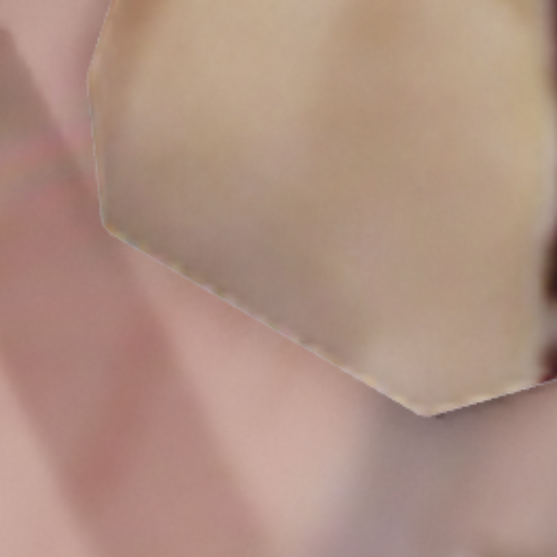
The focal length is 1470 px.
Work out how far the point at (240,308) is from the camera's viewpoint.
Somewhere near 10.6 centimetres.
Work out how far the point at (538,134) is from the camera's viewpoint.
Somewhere near 10.3 centimetres.
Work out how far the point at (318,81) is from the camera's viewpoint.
Somewhere near 10.2 centimetres.
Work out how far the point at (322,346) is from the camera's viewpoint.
Somewhere near 10.5 centimetres.
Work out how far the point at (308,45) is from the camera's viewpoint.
Somewhere near 10.2 centimetres.
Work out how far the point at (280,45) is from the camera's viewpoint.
Somewhere near 10.2 centimetres.
